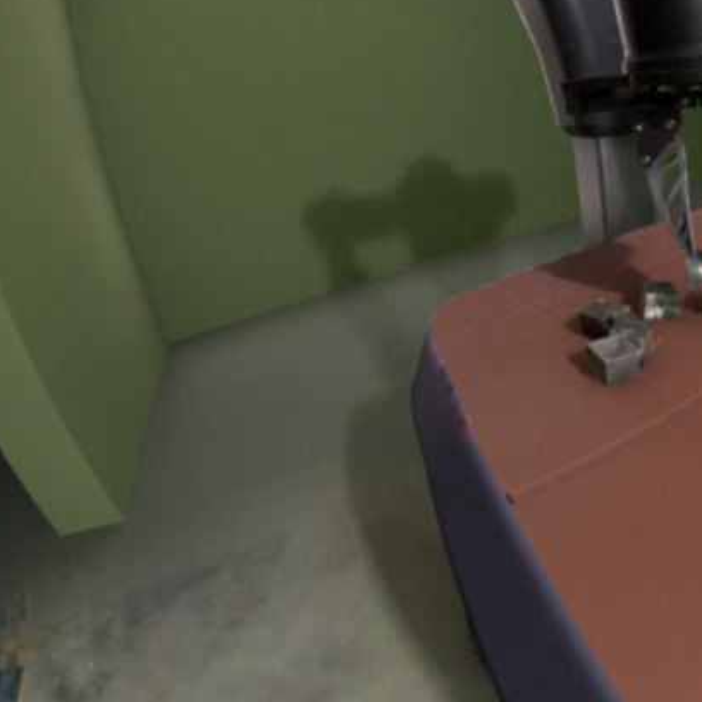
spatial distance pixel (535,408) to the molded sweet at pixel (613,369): 4.3 centimetres
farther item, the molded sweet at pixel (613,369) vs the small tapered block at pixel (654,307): the small tapered block
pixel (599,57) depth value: 49.4 centimetres
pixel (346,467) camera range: 139.4 centimetres
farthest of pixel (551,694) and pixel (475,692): pixel (475,692)
